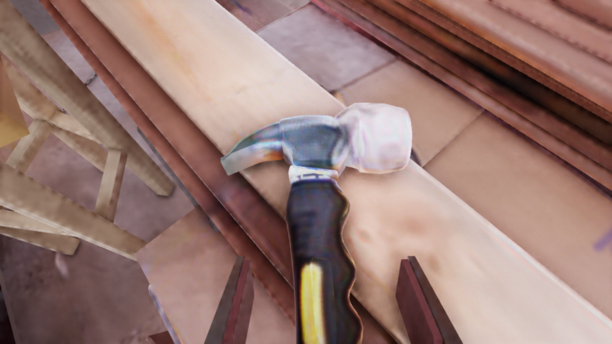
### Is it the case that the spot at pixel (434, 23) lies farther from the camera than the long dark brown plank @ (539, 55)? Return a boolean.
True

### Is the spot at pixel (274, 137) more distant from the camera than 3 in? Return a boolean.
True

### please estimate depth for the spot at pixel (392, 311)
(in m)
Roughly 0.156 m.

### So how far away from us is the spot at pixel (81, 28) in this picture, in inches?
I'd say 10.7 in.

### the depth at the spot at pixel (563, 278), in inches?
That's 7.9 in.

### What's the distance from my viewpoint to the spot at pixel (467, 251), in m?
Somewhere near 0.168 m.

